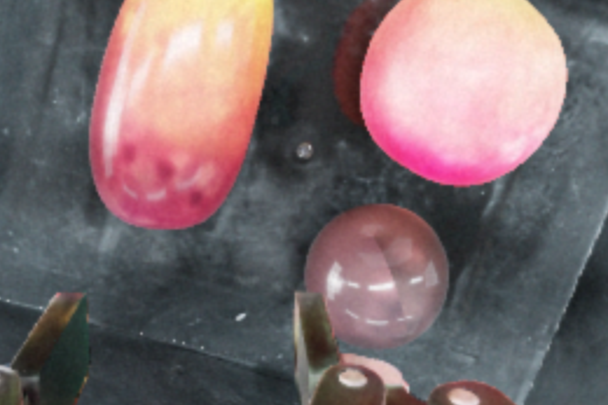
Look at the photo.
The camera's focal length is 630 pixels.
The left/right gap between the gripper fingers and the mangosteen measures 6.9 cm to the right.
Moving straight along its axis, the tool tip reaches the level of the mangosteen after 8.3 cm.
